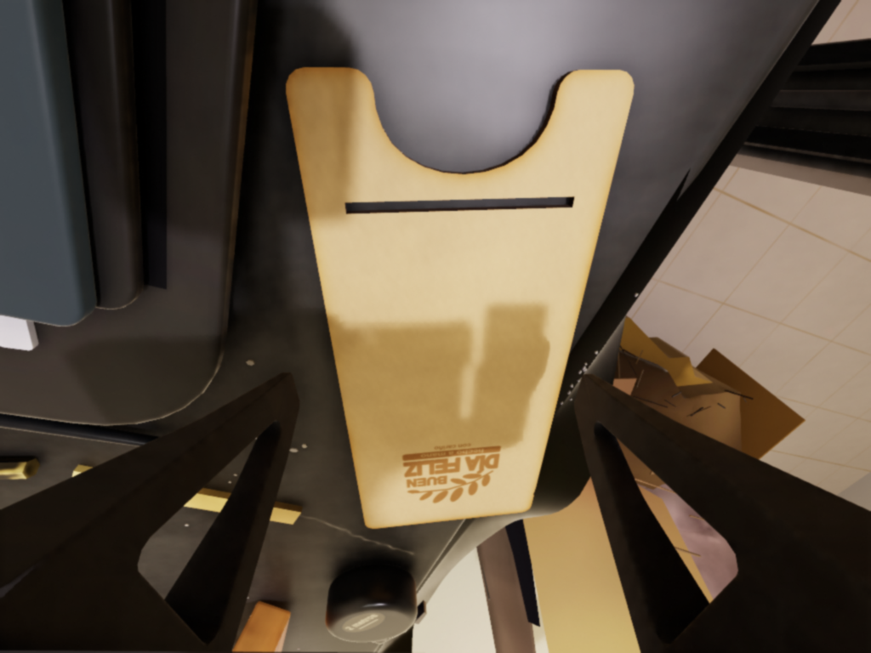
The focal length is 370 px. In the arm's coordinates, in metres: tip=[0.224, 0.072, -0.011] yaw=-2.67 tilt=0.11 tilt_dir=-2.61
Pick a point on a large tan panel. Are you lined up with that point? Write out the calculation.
Large tan panel: at (487, 370)
Spot straight below the gripper: (432, 358)
Offset right in the picture ≈ 0.020 m
Offset up in the picture ≈ -0.007 m
Picture right, in the arm's axes = (cos(yaw), sin(yaw)) = (cos(-2.67), sin(-2.67)) = (-0.891, -0.454)
Picture up, in the arm's axes = (-sin(yaw), cos(yaw)) = (0.454, -0.891)
Move = offset right * picture right + offset up * picture up = 0.020 * (-0.891, -0.454) + (-0.007) * (0.454, -0.891) = (-0.021, -0.003) m
Goal = tip + move = (0.224, 0.072) + (-0.021, -0.003) = (0.203, 0.069) m
Length of the move = sqrt((-0.021)^2 + (-0.003)^2) = 0.021 m
Lined up (within 0.02 m)? 0.021 >= 0.02, so no
